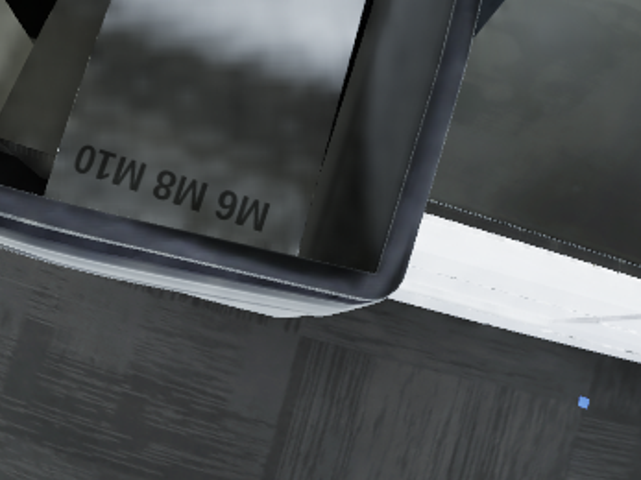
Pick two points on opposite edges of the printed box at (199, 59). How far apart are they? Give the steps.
Real span ≈ 11.8 cm
Endpoints: (99, 33), (339, 96)
Span in pixels = √((339 − 99)² + (96 − 33)²) = 248 px
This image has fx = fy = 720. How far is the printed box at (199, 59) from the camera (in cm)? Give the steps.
Depth = focal length × real span / span in pixels = 720 × 11.8 / 248 = 34.3 cm
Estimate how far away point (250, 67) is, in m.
0.332
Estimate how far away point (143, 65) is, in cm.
32.7
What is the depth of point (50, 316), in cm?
130.3
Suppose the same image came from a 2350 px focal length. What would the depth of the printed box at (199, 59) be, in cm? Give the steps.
Depth = focal length × real span / span in pixels = 2350 × 11.8 / 248 = 111.8 cm
